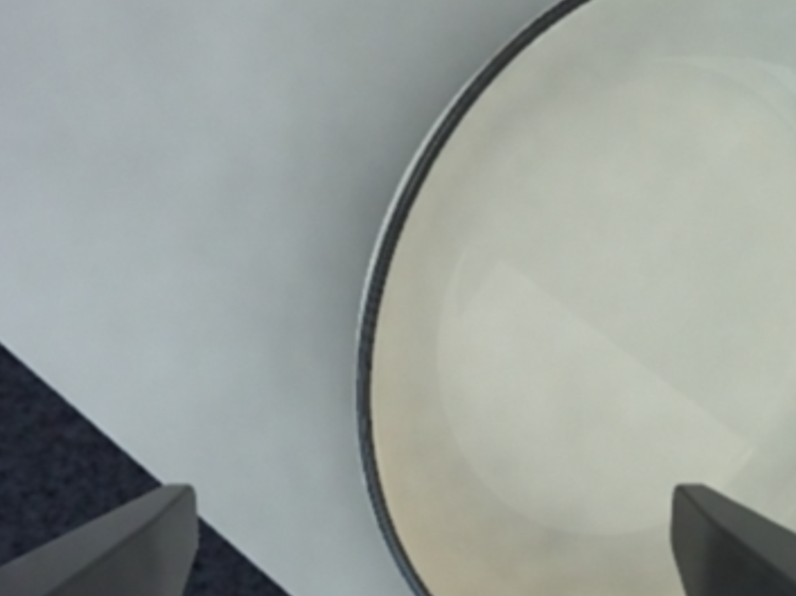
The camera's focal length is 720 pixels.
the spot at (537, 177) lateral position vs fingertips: right: 0.024 meters
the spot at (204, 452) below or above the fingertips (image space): above
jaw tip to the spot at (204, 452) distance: 0.078 meters
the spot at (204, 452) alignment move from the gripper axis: left: 0.053 meters and down: 0.017 meters
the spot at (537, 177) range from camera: 0.175 meters
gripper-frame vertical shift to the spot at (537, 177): up: 0.044 meters
